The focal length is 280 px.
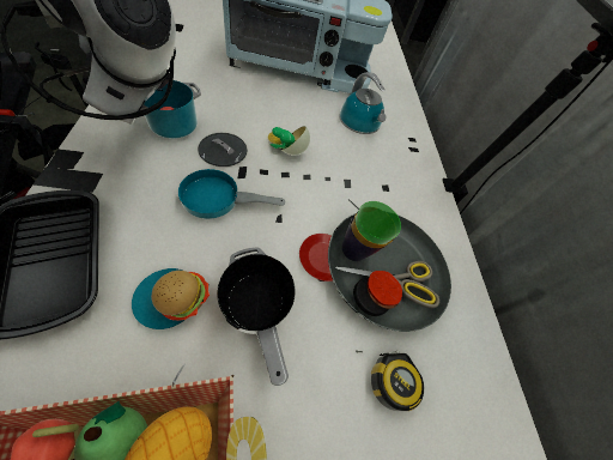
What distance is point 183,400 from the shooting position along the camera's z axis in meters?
0.365

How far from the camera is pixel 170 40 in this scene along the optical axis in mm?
314

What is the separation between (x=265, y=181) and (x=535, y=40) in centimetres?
92.4

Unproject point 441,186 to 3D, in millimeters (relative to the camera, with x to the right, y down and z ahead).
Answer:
(349, -113, 725)

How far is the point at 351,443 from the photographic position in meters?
0.403

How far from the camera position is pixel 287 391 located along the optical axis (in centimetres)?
42.5

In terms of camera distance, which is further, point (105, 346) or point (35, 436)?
point (105, 346)

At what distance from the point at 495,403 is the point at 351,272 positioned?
315mm

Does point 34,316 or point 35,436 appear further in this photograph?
point 34,316

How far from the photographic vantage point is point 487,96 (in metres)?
1.011

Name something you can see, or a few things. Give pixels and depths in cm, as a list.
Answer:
- purple cup (350, 252): 52.2 cm
- large grey disc (387, 260): 56.9 cm
- black pot (260, 294): 48.7 cm
- teal kettle (371, 115): 74.7 cm
- teal pan (212, 203): 57.8 cm

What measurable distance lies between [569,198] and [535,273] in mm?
211

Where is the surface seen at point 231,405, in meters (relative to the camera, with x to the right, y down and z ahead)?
(-0.086, 0.202, 0.322)

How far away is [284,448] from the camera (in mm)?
387

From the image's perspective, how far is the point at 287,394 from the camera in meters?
0.422

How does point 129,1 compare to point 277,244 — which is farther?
point 277,244

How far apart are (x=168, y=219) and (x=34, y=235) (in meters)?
0.211

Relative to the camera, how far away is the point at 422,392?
421 mm
